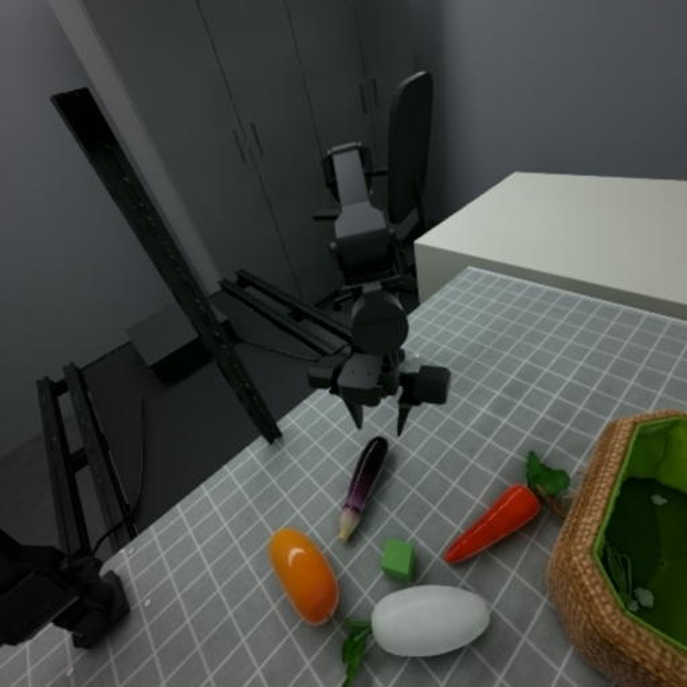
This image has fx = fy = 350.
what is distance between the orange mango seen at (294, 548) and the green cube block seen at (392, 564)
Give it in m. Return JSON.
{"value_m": 0.123}
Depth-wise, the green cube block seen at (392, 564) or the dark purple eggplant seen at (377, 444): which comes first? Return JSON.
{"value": "green cube block"}
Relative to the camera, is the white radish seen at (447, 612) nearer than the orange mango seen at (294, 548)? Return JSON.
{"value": true}
